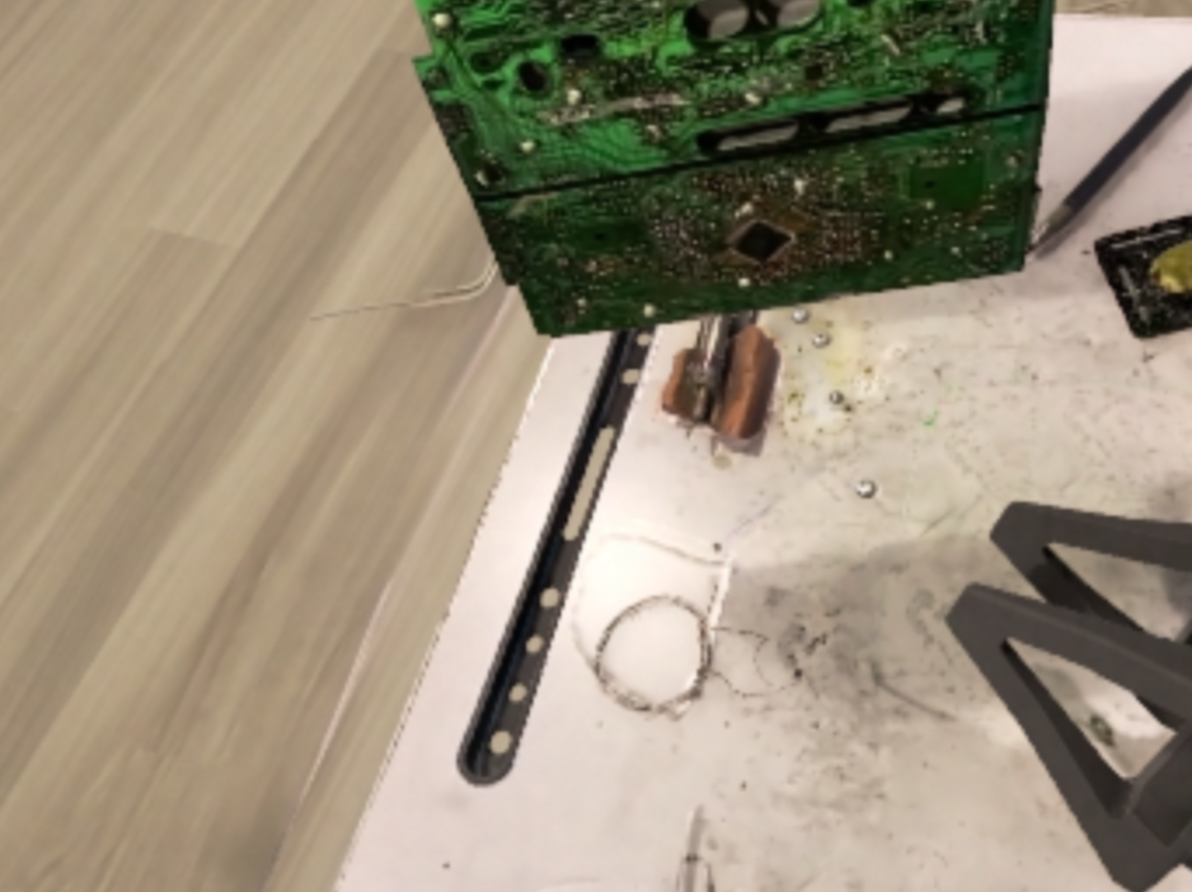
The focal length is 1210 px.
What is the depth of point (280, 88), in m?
1.166
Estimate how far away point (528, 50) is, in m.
0.339
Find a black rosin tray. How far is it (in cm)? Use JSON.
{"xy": [1183, 277], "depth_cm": 51.7}
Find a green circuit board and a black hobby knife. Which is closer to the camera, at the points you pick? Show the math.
Green circuit board: pixel (810, 67), depth ~ 34.5 cm
Black hobby knife: pixel (1148, 127), depth ~ 56.6 cm
Depths: 34.5 < 56.6
Closer: green circuit board
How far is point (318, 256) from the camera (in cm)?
102.9
